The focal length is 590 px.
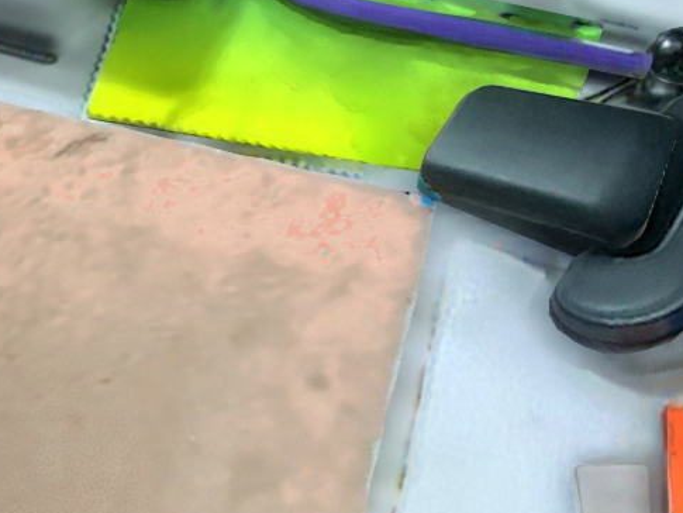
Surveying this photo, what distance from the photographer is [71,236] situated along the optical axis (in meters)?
0.181

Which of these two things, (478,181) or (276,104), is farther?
(276,104)

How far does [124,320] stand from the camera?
0.572 ft

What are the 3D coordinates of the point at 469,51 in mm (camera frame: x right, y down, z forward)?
(43, -69, 200)

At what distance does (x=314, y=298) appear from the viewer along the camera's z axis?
0.177 m

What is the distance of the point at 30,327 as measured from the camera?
0.174 metres

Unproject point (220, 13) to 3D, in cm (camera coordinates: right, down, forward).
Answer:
(-4.2, -8.3, 20.3)

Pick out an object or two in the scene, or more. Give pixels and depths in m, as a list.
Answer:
- small light grey block (607, 512): 0.161 m

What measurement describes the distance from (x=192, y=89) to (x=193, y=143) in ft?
0.065

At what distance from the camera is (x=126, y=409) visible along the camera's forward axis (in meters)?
0.168

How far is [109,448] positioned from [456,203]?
0.403 feet

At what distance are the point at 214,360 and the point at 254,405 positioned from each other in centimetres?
1.7

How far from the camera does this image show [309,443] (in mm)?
166

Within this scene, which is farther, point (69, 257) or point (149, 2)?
point (149, 2)

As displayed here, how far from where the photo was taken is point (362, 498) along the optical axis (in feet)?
0.533

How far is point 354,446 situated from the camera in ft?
0.545

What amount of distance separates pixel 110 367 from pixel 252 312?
0.142 feet

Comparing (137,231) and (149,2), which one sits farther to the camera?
(149,2)
